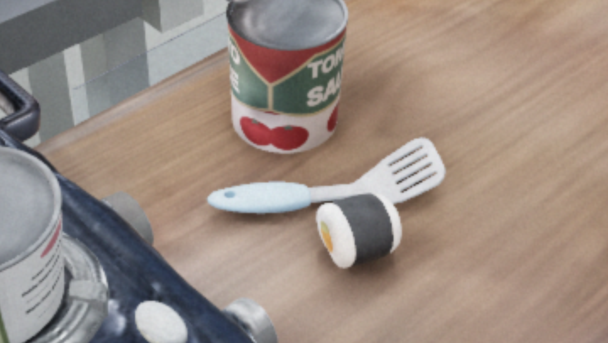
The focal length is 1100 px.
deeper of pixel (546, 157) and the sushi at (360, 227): Pixel (546, 157)
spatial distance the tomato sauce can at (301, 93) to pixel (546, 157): 6 in
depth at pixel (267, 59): 22 in
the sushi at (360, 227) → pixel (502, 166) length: 5 in
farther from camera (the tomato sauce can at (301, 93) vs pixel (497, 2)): Pixel (497, 2)
